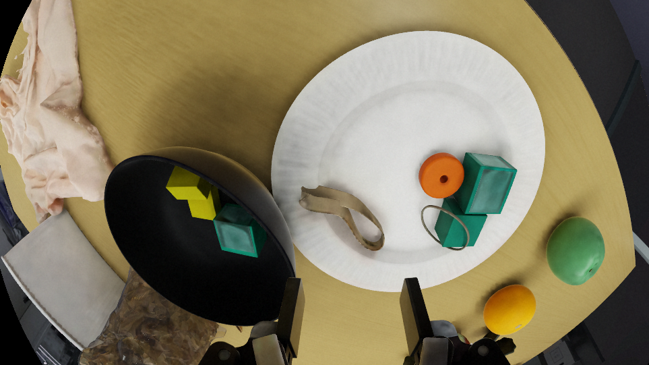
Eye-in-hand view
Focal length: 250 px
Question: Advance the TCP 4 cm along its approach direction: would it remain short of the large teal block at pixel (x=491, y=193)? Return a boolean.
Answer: True

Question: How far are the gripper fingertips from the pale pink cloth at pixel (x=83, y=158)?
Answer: 29 cm

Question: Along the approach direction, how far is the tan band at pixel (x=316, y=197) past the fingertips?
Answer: 6 cm

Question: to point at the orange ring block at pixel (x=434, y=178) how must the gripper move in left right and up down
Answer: Right by 6 cm, then up by 3 cm

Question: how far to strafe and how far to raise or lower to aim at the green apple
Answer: Right by 25 cm, then down by 4 cm

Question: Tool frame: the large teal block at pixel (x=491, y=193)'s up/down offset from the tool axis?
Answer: Up by 3 cm

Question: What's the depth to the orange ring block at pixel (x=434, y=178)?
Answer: 17 cm

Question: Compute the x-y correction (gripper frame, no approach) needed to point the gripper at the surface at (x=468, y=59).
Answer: Right by 8 cm, then up by 12 cm

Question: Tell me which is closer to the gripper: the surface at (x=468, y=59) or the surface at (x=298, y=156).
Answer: The surface at (x=298, y=156)

